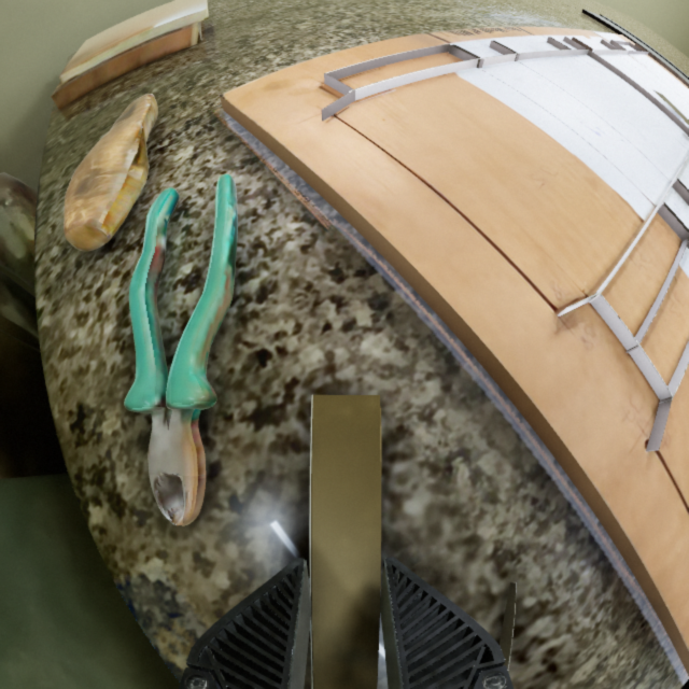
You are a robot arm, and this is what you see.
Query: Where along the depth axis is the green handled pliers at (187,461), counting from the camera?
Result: That's 0.117 metres.
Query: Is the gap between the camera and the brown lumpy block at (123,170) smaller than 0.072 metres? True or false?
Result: False.
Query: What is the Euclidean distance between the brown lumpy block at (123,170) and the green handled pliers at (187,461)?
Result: About 0.173 metres, straight-line.
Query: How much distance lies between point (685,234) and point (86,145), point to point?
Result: I get 0.482 metres.
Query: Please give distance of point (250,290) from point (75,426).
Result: ~0.116 metres
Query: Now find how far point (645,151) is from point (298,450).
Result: Somewhere around 0.355 metres.
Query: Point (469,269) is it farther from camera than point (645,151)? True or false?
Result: False.
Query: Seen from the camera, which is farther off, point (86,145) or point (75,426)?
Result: Probably point (86,145).
